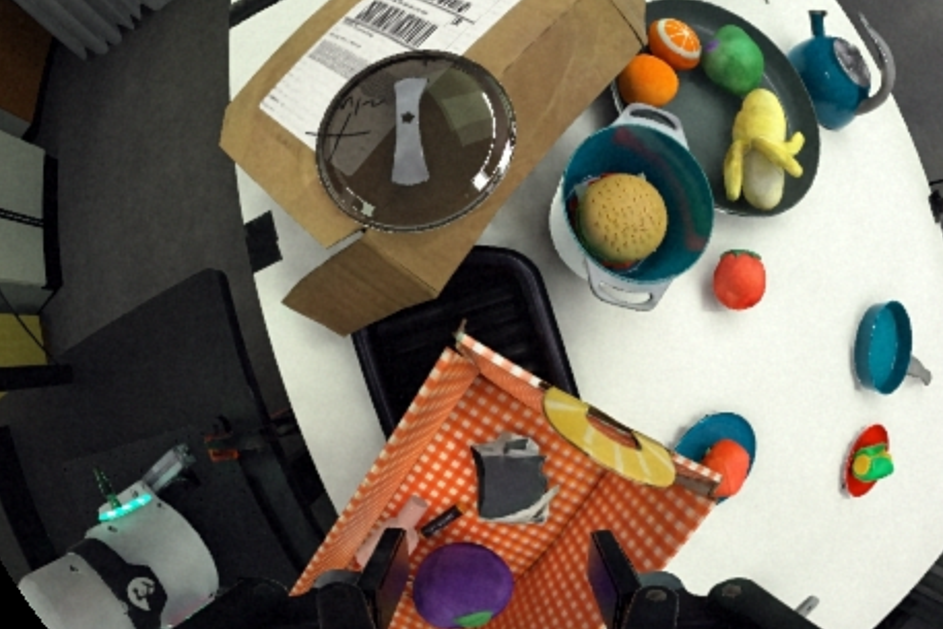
Vertically, in the tool's frame, how far is it from the tool tip's line to the blue pot seen at (681, 184)?
A) down 18.5 cm
B) up 18.5 cm
B)
How far is the spot at (531, 161) in front of your fingers, counting only the gripper's forward direction?
A) 10.8 cm
B) 18.8 cm
A)
distance gripper fingertips→the glass lid seen at (457, 149)?
A) 11.0 cm
B) 6.8 cm
C) 17.8 cm
C)
How far left/right, up/down and in/out from the fingertips is the toy hamburger seen at (609, 238)?
A) left 7.8 cm, then down 13.9 cm, then forward 14.2 cm
B) right 7.8 cm, then down 13.9 cm, then forward 14.2 cm
C) left 7.8 cm, then up 13.9 cm, then forward 14.2 cm
D) right 7.8 cm, then up 13.9 cm, then forward 14.2 cm
D)
From the fingertips, how far forward (along the gripper axis) is the yellow toy seen at (752, 163)?
A) 23.6 cm
B) 35.8 cm
C) 54.3 cm
D) 15.6 cm
D)
Do you know how far the fingertips are from the spot at (783, 520)?
A) 64.8 cm
B) 41.6 cm
B)
Say how far the tool tip is from the spot at (343, 330).
A) 10.8 cm
B) 20.9 cm
C) 5.6 cm
B)
